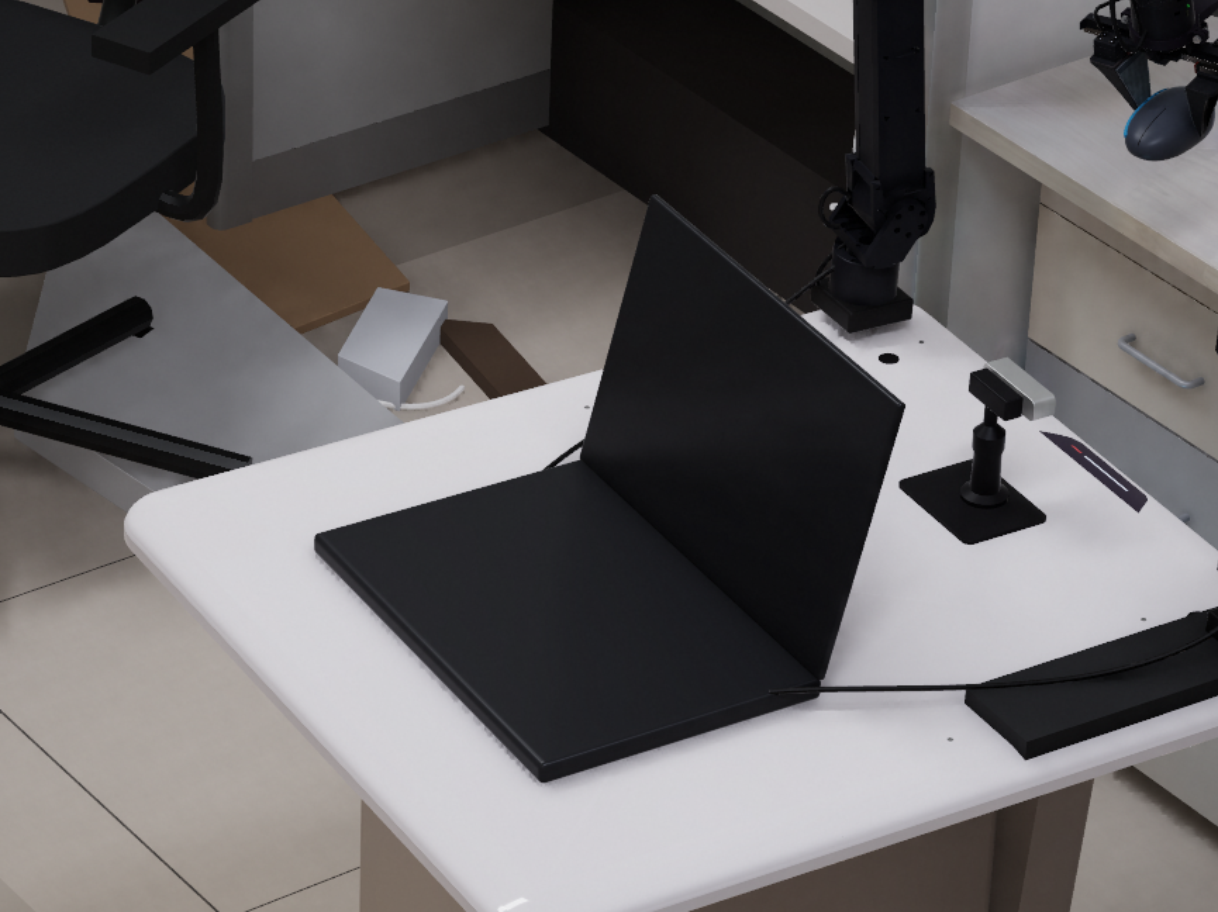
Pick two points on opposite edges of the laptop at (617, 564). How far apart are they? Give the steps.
Actual span ≈ 41.0 cm
Edges: (471, 712), (834, 345)
Apparent span = √((834 − 471)² + (712 − 345)²) = 516 px
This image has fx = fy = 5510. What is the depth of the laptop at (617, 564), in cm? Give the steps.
Depth = focal length × actual span ÷ apparent span = 5510 × 41.0 ÷ 516 = 437.8 cm
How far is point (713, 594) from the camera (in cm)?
449.9
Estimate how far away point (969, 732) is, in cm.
438.0
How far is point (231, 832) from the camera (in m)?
5.525
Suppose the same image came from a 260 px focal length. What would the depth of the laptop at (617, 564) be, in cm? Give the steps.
Depth = focal length × actual span ÷ apparent span = 260 × 41.0 ÷ 516 = 20.7 cm
